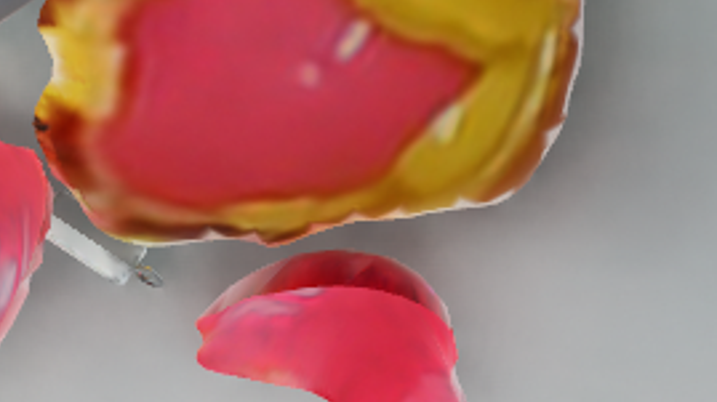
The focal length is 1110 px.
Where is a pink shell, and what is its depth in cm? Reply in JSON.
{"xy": [326, 344], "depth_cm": 16.8}
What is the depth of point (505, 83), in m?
0.140
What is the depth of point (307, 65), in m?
0.137
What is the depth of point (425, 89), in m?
0.139
